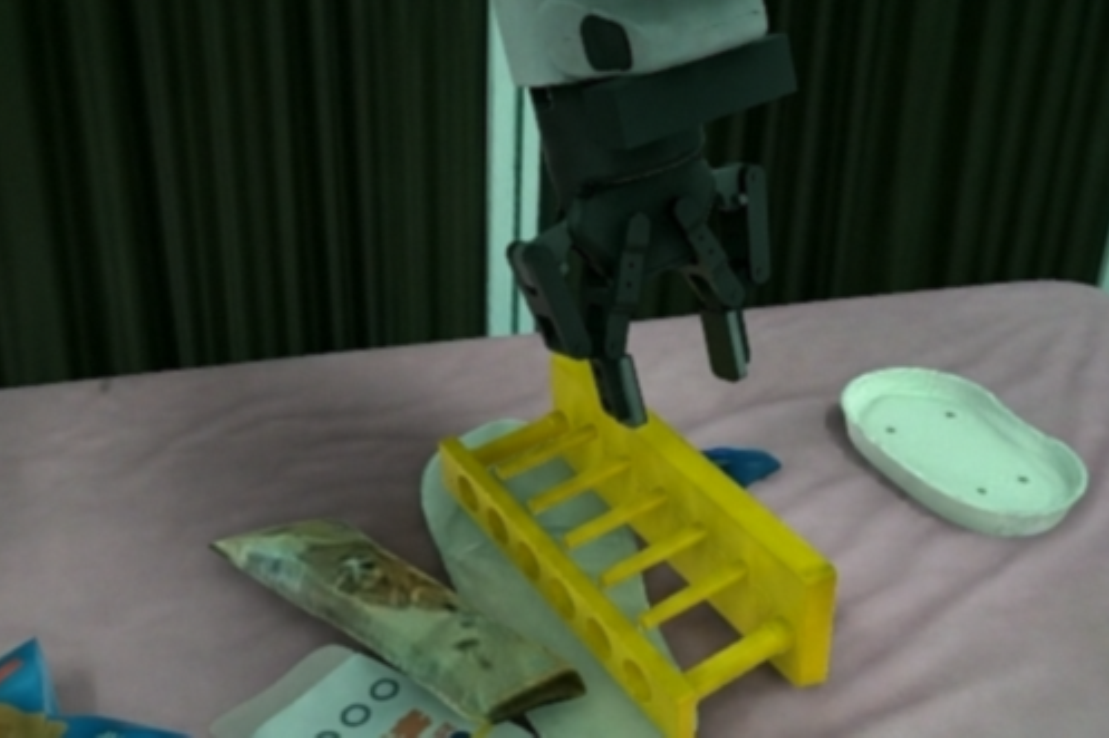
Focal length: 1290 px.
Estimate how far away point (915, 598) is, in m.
0.686
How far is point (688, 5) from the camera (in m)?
0.519
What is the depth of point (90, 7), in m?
1.009
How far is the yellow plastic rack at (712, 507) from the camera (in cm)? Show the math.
Physical span ≈ 10.7 cm
Opposite edges: (564, 621), (728, 477)
Span in the image = √((728 − 564)² + (621 − 477)²) = 218 px
Depth = focal length × physical span / span in the image = 1290 × 10.7 / 218 = 63.3 cm
